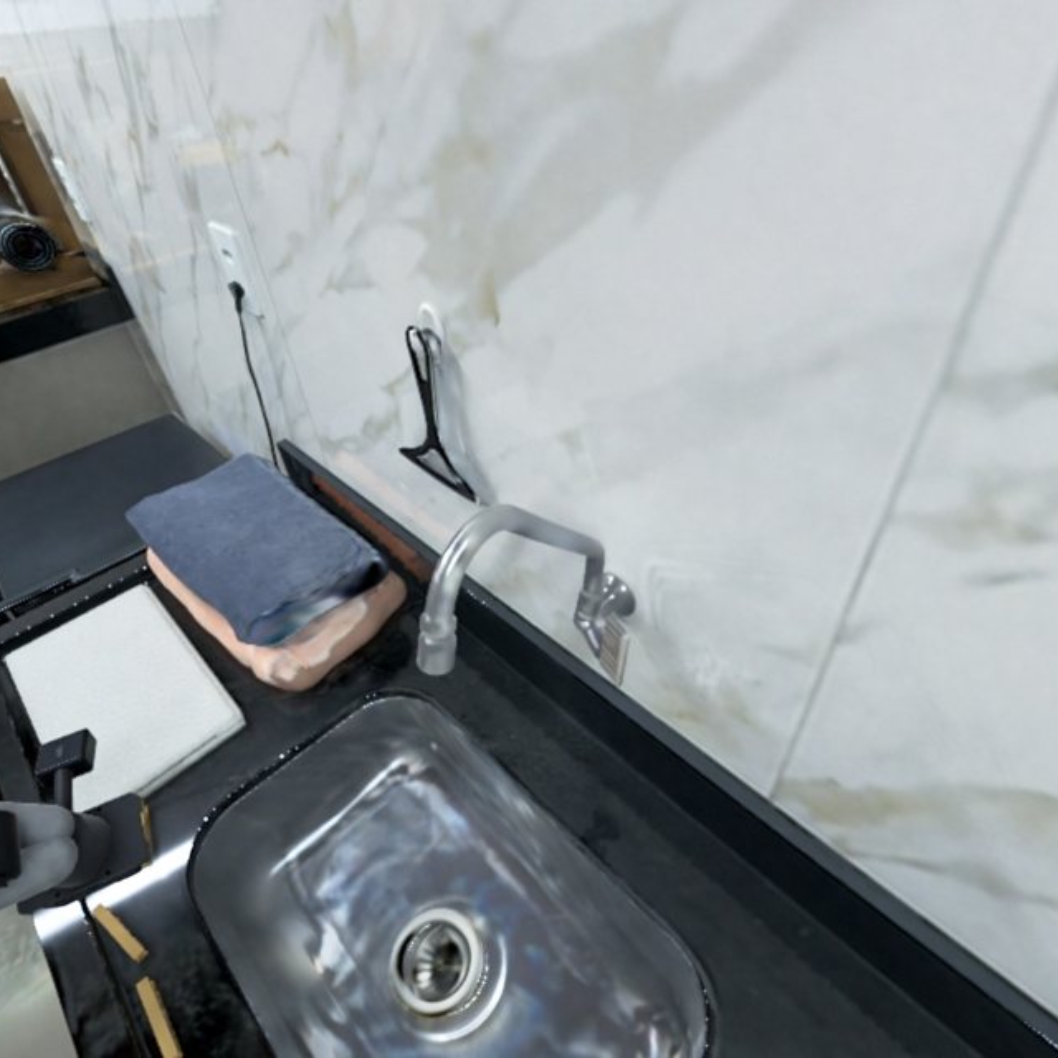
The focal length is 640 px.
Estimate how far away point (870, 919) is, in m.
0.553
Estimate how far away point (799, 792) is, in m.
0.569
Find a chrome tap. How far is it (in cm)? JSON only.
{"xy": [514, 519], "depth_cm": 39.7}
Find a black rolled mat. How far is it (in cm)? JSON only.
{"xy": [32, 245], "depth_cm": 138.9}
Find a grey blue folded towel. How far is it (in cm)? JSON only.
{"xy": [232, 561], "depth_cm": 84.6}
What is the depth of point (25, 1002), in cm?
137.0
